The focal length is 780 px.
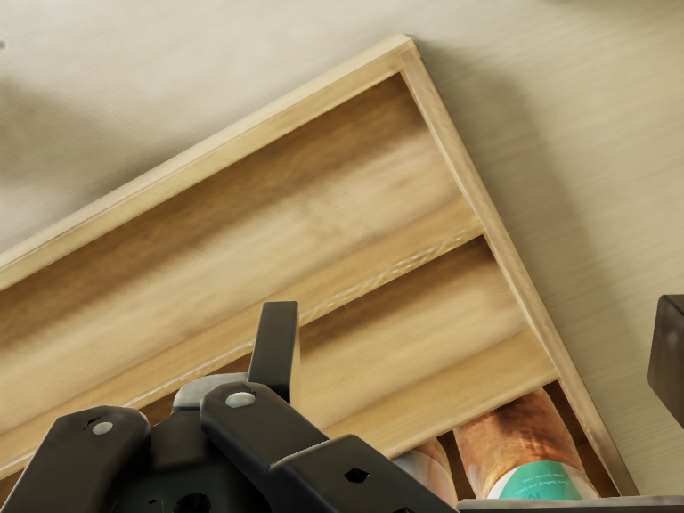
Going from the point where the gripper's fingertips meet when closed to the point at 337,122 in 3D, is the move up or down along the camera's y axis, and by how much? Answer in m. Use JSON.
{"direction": "up", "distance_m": 0.064}

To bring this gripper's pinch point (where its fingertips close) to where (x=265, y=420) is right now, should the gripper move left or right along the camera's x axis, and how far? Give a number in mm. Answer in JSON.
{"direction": "left", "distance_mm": 38}

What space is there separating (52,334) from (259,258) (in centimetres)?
9.2

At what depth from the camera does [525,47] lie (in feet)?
0.969

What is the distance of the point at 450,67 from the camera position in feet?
0.975

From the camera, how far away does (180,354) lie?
305 mm

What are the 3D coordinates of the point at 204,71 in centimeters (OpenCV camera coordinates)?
(-5.2, -7.0, 29.6)

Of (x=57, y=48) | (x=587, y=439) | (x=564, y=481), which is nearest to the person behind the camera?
(x=564, y=481)

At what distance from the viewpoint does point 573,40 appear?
0.968 ft

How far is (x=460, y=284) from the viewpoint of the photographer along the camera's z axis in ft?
1.036

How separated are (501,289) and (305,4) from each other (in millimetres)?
136

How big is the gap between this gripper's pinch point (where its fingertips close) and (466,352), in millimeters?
158

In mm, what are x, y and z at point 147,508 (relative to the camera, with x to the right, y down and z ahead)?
(-28, 36, 111)

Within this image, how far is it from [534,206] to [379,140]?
0.070 m

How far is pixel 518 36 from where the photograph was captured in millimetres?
294

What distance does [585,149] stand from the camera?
30.8 centimetres

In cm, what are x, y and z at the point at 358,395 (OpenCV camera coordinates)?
(0.7, 5.9, 33.1)

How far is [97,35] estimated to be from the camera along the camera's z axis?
0.954 feet

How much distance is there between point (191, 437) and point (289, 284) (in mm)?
198

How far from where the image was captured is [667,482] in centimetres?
35.8

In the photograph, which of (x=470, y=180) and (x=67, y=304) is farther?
(x=67, y=304)

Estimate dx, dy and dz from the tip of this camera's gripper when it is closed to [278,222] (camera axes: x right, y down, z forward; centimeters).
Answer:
(-5.3, -2.7, 13.4)

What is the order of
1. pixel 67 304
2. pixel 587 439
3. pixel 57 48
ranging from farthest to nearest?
pixel 587 439 > pixel 67 304 > pixel 57 48

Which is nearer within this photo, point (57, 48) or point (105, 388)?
point (57, 48)

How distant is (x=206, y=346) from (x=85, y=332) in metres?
0.057

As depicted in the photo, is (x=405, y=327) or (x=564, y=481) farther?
(x=405, y=327)

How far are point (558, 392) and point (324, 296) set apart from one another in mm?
120
